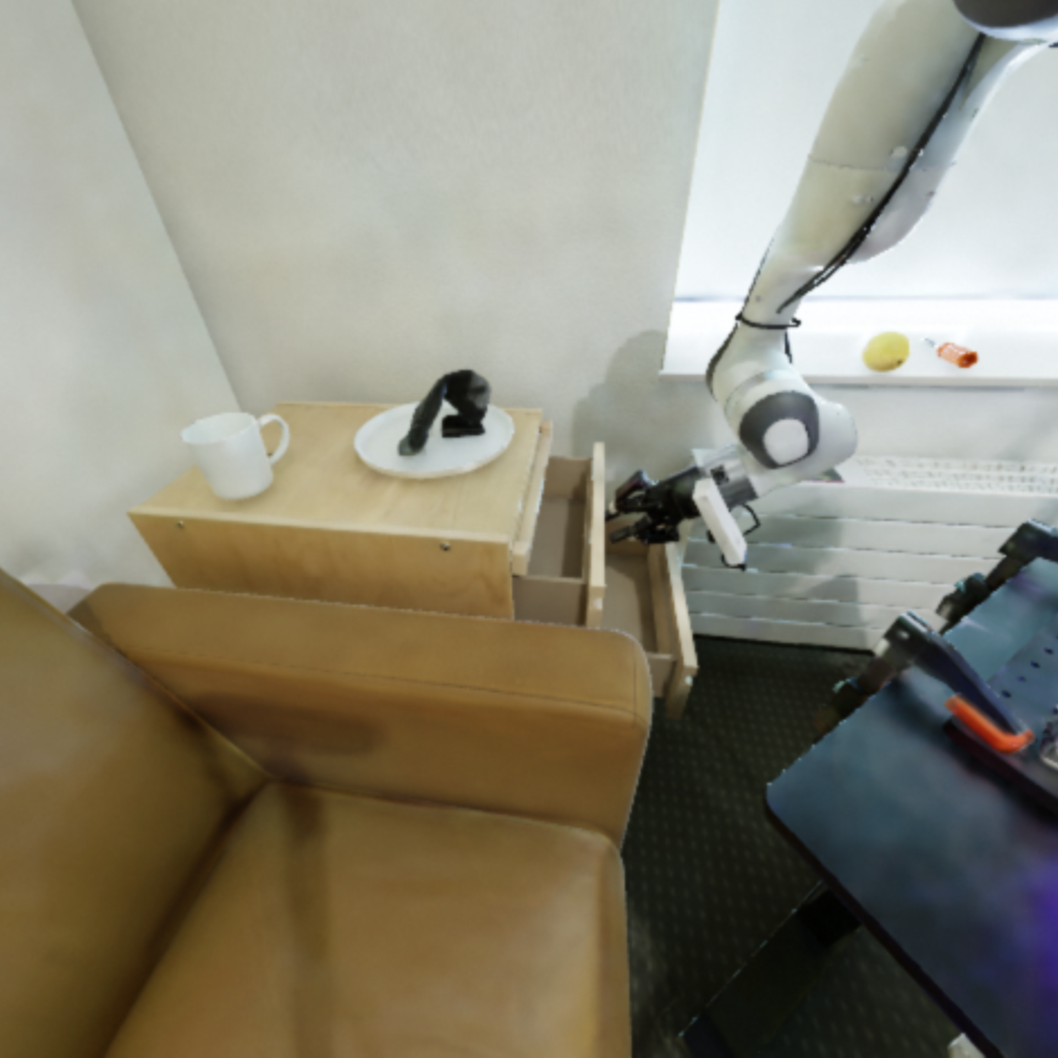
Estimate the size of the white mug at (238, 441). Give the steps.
Real span ≈ 12.4 cm
Opposite edges: (224, 413), (263, 491)
Apparent span = √((263 - 224)² + (491 - 413)²) = 87 px
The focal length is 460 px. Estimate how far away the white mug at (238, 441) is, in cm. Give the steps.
Distance from the camera = focal length × real span / apparent span = 460 × 12.4 / 87 = 65.6 cm
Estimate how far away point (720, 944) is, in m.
0.793
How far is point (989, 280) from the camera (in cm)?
101.2
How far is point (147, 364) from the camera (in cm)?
86.2
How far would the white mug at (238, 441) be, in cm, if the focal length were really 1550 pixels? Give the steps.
Distance from the camera = focal length × real span / apparent span = 1550 × 12.4 / 87 = 220.9 cm
